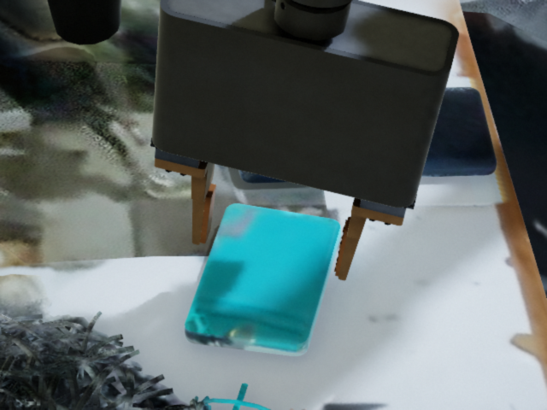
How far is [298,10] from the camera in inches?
29.43

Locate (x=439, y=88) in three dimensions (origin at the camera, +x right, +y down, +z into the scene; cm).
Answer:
(7.9, -5.6, 75.5)

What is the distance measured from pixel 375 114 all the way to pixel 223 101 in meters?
0.076

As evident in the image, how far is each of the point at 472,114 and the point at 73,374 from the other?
321 millimetres

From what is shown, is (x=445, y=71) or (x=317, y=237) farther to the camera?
(x=317, y=237)

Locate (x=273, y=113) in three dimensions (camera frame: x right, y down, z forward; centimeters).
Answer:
(0.0, -4.5, 78.3)

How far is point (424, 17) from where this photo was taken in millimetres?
782

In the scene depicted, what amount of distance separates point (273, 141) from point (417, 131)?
0.074m

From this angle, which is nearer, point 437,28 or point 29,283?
point 437,28

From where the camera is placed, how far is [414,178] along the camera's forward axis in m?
0.794

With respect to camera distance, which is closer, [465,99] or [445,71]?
[445,71]

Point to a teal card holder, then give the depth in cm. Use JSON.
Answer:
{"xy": [255, 312], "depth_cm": 86.2}

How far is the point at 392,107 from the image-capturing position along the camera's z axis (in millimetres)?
764

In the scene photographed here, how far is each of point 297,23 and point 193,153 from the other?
3.90 inches

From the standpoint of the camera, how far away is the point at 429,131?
0.774 metres

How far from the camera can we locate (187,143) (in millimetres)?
808

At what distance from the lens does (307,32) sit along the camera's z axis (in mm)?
754

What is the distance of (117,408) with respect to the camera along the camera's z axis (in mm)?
811
